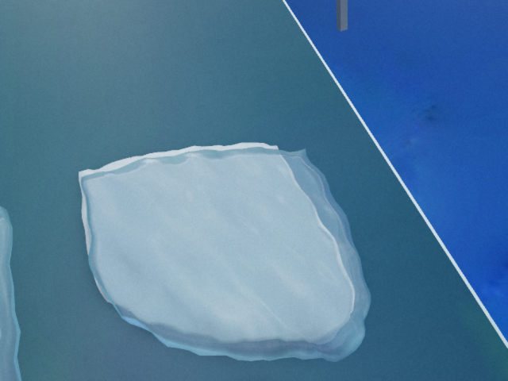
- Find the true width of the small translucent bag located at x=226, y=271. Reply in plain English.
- 6.5 inches, roughly.
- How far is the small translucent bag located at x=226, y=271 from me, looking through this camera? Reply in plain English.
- 13.2 inches.
